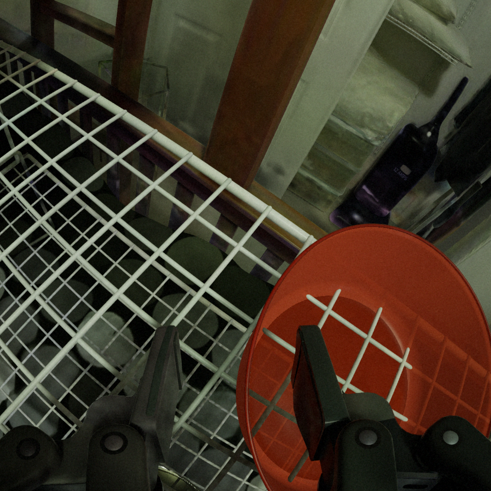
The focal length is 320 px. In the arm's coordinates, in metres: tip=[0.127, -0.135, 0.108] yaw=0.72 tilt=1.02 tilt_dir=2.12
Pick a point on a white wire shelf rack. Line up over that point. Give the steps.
White wire shelf rack: pixel (203, 301)
Going straight down, the gripper lands at: (214, 364)
Error right in the image ≈ 0.029 m (as if seen from straight overhead; perspective puts the point's pixel left of the landing spot)
Error up in the image ≈ 0.101 m
Image right, in the arm's axes = (cos(yaw), sin(yaw)) = (cos(0.72), sin(0.72)) = (0.752, 0.659)
Image up, in the arm's axes = (-sin(yaw), cos(yaw)) = (-0.659, 0.752)
Move = error right * image right + error up * image up = 0.029 * (0.752, 0.659) + 0.101 * (-0.659, 0.752) = (-0.045, 0.095) m
New position = tip + move = (0.127, -0.135) + (-0.045, 0.095) = (0.082, -0.040) m
Distance to move = sqrt((-0.045)^2 + 0.095^2) = 0.105 m
Lined up before moving (within 0.02 m)? 0.105 >= 0.02, so no
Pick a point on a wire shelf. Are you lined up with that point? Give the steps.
Wire shelf: pixel (212, 175)
Going straight down, the gripper lands at: (214, 364)
Error right in the image ≈ -0.006 m
Error up in the image ≈ 0.098 m
Image right, in the arm's axes = (cos(yaw), sin(yaw)) = (cos(0.72), sin(0.72)) = (0.752, 0.659)
Image up, in the arm's axes = (-sin(yaw), cos(yaw)) = (-0.659, 0.752)
Move = error right * image right + error up * image up = -0.006 * (0.752, 0.659) + 0.098 * (-0.659, 0.752) = (-0.069, 0.070) m
New position = tip + move = (0.127, -0.135) + (-0.069, 0.070) = (0.058, -0.065) m
Distance to move = sqrt((-0.069)^2 + 0.070^2) = 0.098 m
Lined up (within 0.02 m)? 0.098 >= 0.02, so no
